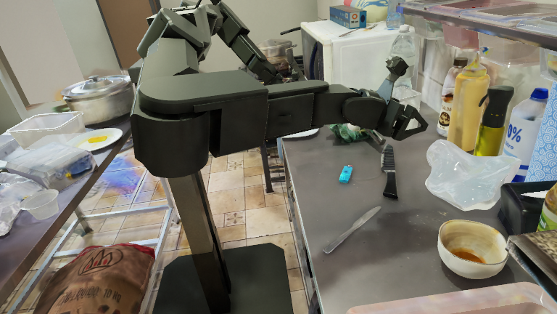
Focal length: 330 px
lens-to-small clear tub located at (47, 208) distance: 1.029m.
measured depth of the small white bowl located at (476, 240): 0.660m.
farther from camera (the point at (54, 258) vs the point at (102, 97)): The point at (54, 258).
depth reading for the white plastic bag located at (481, 179): 0.771m.
the point at (327, 296) camera range: 0.618m.
depth to the point at (397, 164): 0.986m.
camera range to the point at (115, 215): 2.262m.
